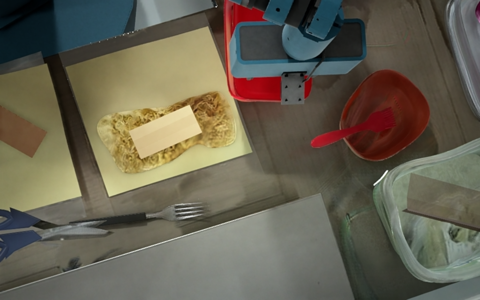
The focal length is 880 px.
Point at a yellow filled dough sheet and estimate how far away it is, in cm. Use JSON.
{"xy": [121, 71], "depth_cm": 135.7}
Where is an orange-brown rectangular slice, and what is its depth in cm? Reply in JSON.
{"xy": [17, 129], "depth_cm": 132.9}
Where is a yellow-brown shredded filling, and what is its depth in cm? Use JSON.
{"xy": [210, 119], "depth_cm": 135.3}
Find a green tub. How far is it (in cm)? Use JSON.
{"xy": [381, 192], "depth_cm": 121.3}
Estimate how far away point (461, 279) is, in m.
1.203
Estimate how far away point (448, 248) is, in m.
1.264
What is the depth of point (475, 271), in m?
1.208
